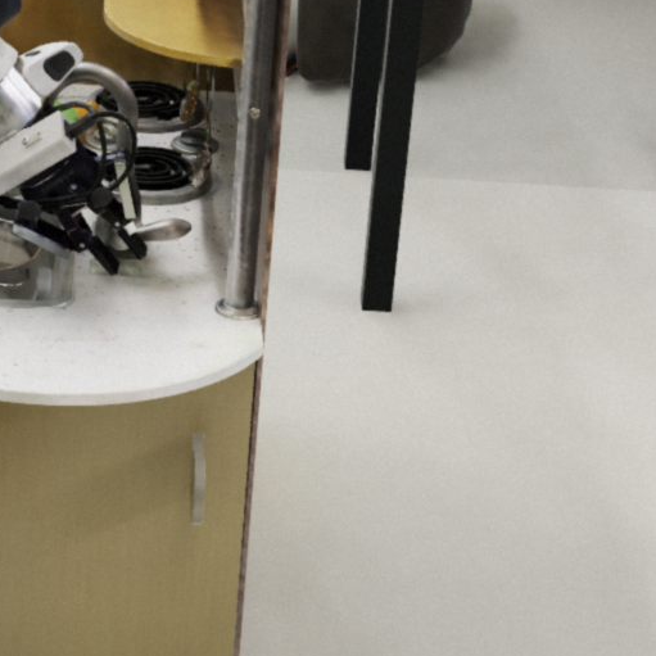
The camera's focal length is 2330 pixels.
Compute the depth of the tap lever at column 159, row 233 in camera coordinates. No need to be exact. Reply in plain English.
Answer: It's about 7 ft away.
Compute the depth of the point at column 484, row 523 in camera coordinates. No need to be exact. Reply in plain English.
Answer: It's about 10 ft away.
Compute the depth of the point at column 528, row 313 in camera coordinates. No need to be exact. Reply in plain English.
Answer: It's about 12 ft away.
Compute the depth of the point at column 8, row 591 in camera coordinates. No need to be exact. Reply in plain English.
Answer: It's about 7 ft away.
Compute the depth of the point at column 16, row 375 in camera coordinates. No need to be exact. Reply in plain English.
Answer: It's about 7 ft away.
